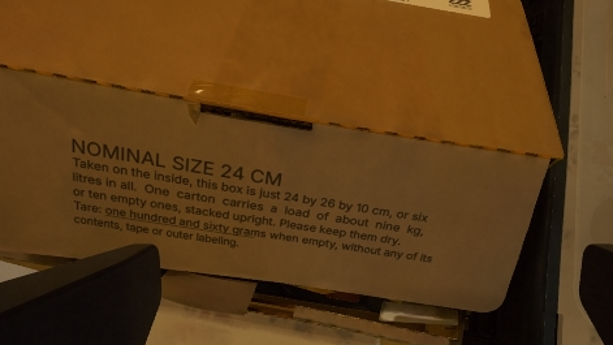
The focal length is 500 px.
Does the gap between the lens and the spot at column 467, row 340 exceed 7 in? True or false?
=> True
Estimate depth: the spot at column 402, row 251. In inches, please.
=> 9.8 in
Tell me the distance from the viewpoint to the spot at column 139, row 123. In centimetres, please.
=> 22.7 cm
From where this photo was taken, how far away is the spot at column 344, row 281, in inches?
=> 10.2 in
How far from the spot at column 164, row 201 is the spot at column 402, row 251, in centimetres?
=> 11.8 cm
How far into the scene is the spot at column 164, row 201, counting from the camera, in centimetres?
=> 24.3 cm
